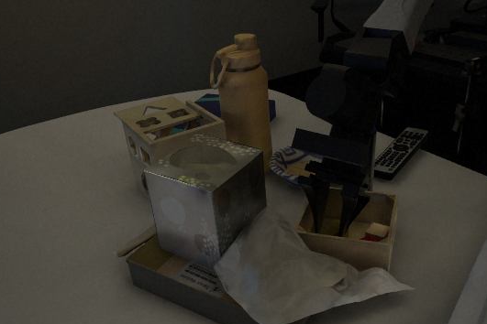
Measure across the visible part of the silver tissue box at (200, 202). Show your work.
Physical span: about 16.8 cm
Edges: (184, 257), (219, 138)
Span in the image = sqrt((219 - 184)^2 + (257 - 138)^2) = 124 px
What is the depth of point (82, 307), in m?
0.685
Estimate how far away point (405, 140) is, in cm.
100.1
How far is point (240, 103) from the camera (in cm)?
88.3
